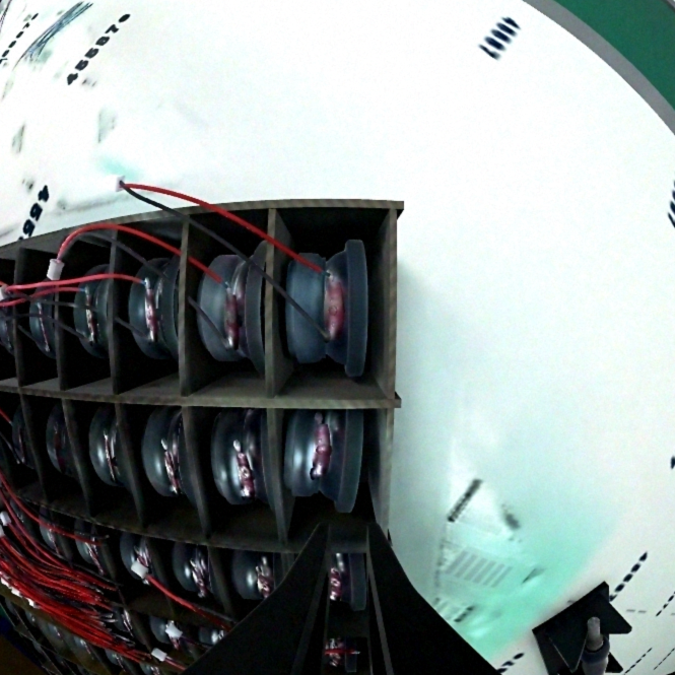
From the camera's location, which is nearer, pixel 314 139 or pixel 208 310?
pixel 208 310

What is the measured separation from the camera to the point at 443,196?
0.539 feet

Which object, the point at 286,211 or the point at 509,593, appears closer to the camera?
the point at 286,211

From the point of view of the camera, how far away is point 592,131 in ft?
0.53

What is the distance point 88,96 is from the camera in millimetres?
157

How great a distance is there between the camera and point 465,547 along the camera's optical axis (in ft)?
0.58

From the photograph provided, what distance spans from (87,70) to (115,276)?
21.5 cm

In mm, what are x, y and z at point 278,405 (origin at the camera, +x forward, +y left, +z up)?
(111, 20, -22)

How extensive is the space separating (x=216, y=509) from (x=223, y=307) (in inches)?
3.34

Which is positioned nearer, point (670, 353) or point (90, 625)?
point (90, 625)

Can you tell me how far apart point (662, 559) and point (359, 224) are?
434 millimetres

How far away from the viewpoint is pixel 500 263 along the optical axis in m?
0.17

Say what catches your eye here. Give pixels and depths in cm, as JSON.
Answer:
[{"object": "loudspeaker", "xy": [318, 320], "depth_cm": 11.7}]

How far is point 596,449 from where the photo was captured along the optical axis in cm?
17.5

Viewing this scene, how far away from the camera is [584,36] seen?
15.3 centimetres

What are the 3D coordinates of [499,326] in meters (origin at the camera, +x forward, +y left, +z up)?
(0.169, -0.086, 0.006)

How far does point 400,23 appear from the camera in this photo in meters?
0.16
